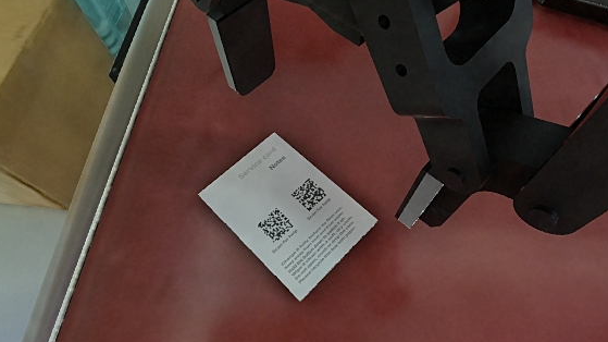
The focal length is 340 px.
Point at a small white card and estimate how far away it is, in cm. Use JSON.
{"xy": [267, 210], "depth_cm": 15.9}
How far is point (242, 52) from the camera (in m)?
0.130
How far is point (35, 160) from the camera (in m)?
0.894
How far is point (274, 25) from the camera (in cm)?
21.9
